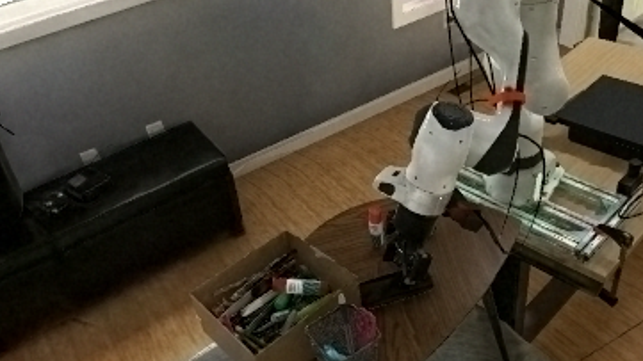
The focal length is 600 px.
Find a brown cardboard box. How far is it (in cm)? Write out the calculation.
Location: (284, 354)
Edge pixels: (224, 352), (323, 252)
Apparent size = √((323 − 224)² + (352 − 252)²) = 141 px
Actual size ≈ 25.3 cm
Distance from the camera = focal length × actual size ÷ apparent size = 600 × 25.3 ÷ 141 = 107.7 cm
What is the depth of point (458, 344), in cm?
163.9
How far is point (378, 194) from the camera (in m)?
2.910
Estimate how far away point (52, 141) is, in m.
2.552
